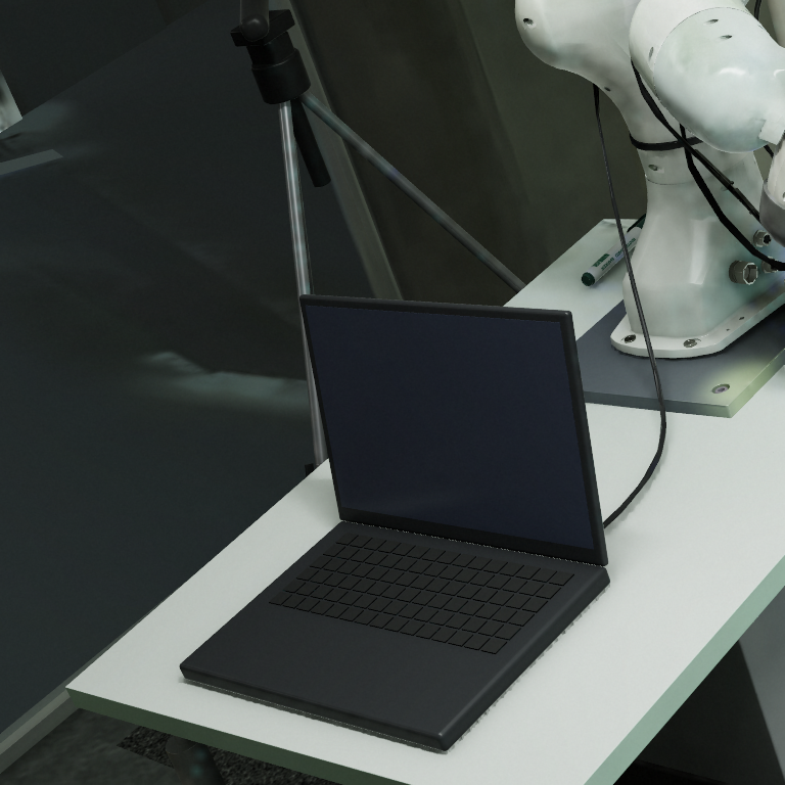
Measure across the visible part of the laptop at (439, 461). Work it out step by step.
Physical size ≈ 37.2 cm
Endpoints: (365, 729), (483, 305)
Size in pixels = √((483 - 365)² + (729 - 305)²) = 440 px
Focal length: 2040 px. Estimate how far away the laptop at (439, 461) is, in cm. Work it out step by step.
Depth = focal length × physical size / size in pixels = 2040 × 37.2 / 440 = 172.5 cm
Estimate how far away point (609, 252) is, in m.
2.29
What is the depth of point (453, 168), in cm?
334.5
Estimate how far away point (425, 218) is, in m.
3.47
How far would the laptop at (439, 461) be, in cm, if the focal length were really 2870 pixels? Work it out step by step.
Depth = focal length × physical size / size in pixels = 2870 × 37.2 / 440 = 242.6 cm
